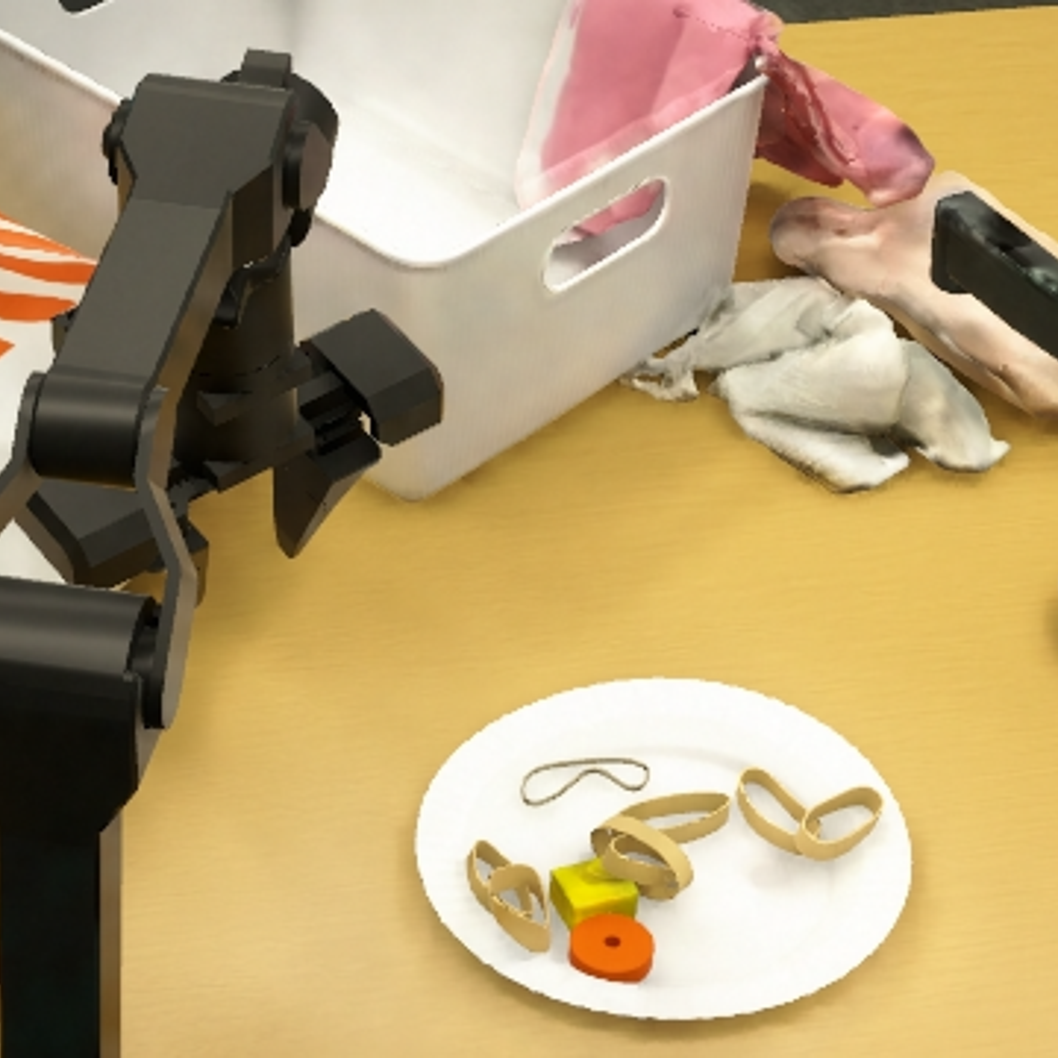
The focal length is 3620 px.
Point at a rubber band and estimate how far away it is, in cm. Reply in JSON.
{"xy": [800, 809], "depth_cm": 169.1}
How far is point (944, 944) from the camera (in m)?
1.646
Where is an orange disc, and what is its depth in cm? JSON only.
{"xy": [609, 938], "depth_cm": 161.4}
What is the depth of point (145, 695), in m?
1.251
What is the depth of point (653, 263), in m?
1.918
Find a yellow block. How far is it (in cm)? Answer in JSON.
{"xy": [592, 894], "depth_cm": 162.4}
